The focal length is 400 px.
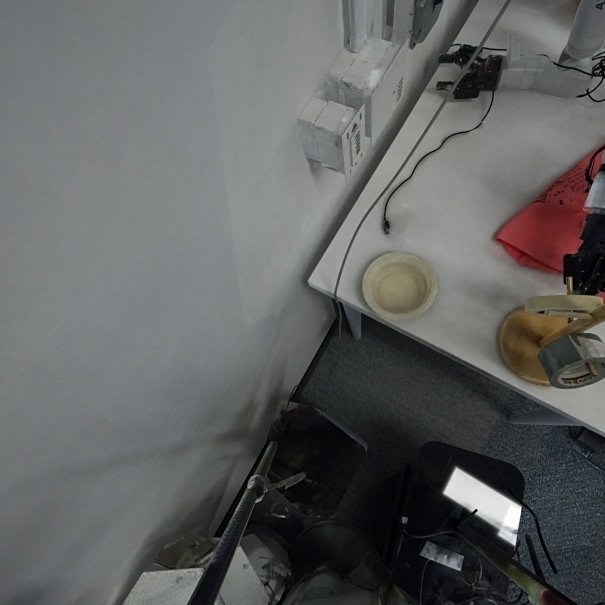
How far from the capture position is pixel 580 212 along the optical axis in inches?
33.19

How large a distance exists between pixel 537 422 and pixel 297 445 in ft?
2.377

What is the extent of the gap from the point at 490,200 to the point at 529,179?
0.334 feet

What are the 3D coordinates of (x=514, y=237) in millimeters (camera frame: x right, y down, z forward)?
(461, -140, 862)

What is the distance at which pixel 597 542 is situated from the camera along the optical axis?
128.7 centimetres

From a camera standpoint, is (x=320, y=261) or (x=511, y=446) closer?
(x=320, y=261)

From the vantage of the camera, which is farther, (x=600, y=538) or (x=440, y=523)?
(x=600, y=538)

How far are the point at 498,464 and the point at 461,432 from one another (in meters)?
0.408

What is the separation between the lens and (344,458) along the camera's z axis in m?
1.084

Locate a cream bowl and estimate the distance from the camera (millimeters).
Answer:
[411, 278], 900 millimeters

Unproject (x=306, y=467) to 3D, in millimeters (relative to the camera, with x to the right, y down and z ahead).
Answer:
(11, 455, 1092)

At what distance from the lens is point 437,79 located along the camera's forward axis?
105.8cm

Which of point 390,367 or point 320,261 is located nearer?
point 320,261

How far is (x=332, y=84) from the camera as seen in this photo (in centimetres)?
64.8

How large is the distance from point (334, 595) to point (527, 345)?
84.7cm

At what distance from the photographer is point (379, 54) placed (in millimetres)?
645

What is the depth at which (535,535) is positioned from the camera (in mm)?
1320

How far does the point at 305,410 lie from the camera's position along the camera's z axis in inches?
44.93
